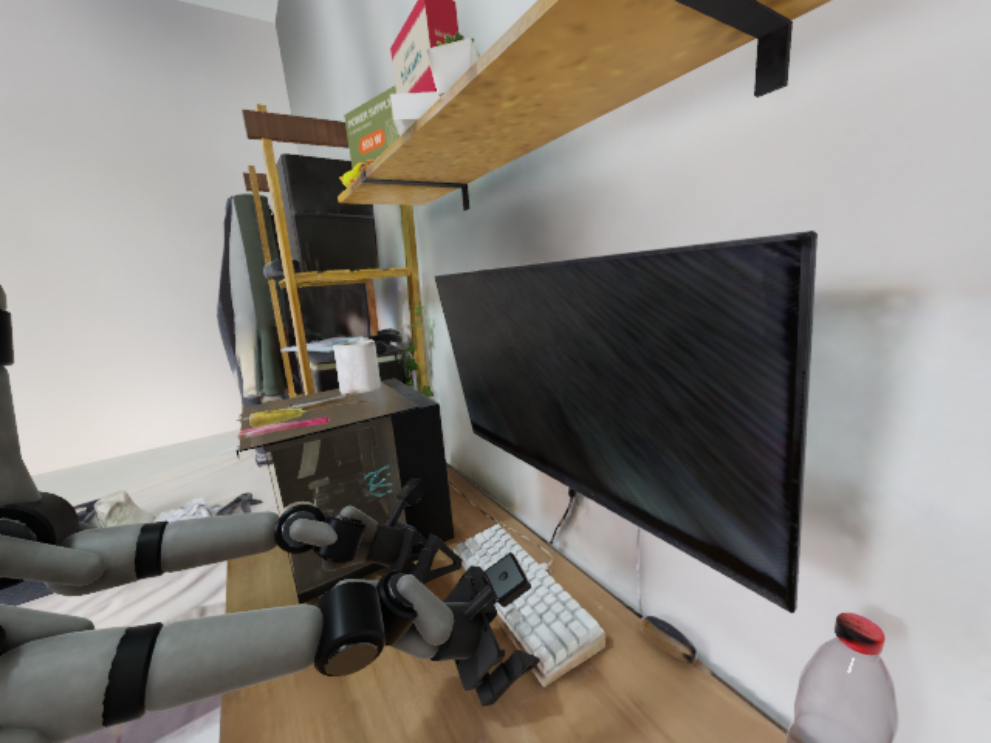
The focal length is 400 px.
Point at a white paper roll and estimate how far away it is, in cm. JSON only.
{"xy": [349, 366], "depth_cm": 81.4}
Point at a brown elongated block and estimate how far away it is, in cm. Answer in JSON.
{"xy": [688, 655], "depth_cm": 50.6}
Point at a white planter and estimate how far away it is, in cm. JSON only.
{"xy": [456, 58], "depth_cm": 42.6}
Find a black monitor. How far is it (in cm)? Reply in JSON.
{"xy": [708, 376], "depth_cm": 29.2}
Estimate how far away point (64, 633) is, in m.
0.31
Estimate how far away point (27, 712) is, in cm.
26.4
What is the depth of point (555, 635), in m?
0.54
